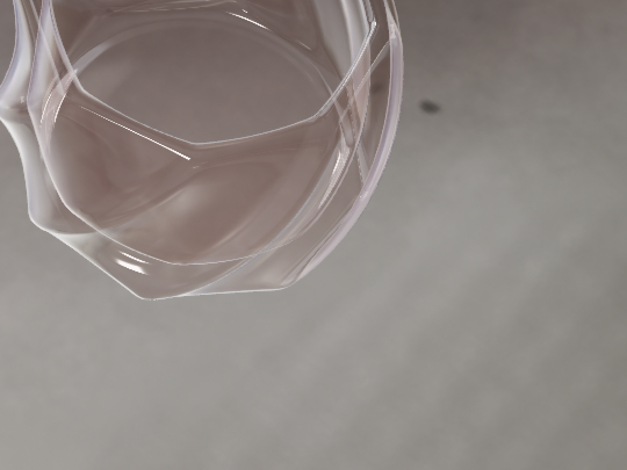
line length pixel (451,377) to the clear pinkish faceted glass near (279,123) (millimeters): 56
the clear pinkish faceted glass near (279,123) depth from viewpoint (millimeters): 484
pixel (113,449) camera depth (millimeters): 456
depth of pixel (240,326) (millimeters): 470
pixel (512,354) depth value (millimeters): 473
pixel (618,369) depth (from camera) (millimeters): 473
